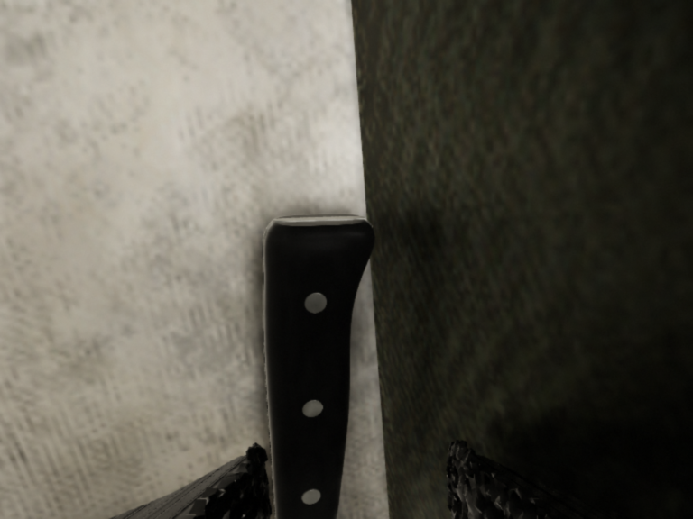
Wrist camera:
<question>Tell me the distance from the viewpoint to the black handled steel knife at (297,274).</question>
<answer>0.103 m</answer>
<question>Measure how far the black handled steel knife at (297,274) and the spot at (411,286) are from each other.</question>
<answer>0.030 m</answer>
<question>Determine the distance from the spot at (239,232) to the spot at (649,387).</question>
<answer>0.094 m</answer>
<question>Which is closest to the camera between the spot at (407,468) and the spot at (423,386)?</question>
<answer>the spot at (423,386)</answer>
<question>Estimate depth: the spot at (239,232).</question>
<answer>0.115 m</answer>
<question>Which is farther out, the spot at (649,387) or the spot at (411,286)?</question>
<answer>the spot at (411,286)</answer>
